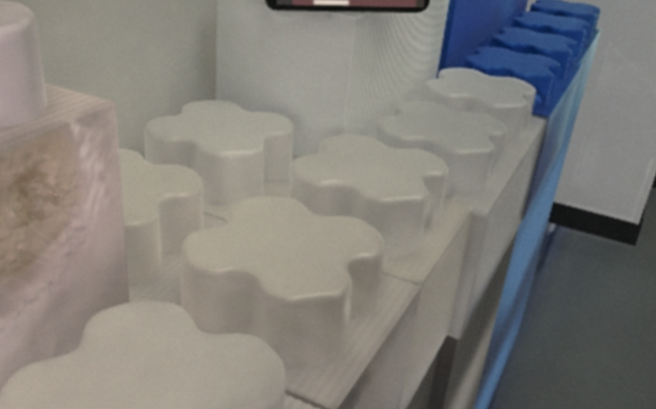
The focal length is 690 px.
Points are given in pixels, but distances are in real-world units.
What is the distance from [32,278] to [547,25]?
3.318 ft

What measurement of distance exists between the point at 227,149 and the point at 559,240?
1772mm

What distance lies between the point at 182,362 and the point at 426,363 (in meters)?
0.341

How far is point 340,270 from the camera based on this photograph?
43.2cm

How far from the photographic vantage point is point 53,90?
1.238ft

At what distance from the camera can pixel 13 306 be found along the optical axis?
34.8cm

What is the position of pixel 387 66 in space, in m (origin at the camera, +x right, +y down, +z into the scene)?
(0.063, -0.147, 0.732)

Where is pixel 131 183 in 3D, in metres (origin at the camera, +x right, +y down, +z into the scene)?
(-0.148, -0.016, 0.514)

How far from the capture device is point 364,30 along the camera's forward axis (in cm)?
64.5

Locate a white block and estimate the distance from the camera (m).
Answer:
(470, 117), 0.720 m

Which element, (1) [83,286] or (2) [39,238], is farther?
(1) [83,286]

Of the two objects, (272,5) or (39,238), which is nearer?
(39,238)

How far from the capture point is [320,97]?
666 mm

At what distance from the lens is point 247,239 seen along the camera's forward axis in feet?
1.496

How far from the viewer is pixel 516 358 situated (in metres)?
1.634

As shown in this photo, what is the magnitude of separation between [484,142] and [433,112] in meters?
0.082

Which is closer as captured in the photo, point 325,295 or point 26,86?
point 26,86

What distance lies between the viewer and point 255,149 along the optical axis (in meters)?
0.591
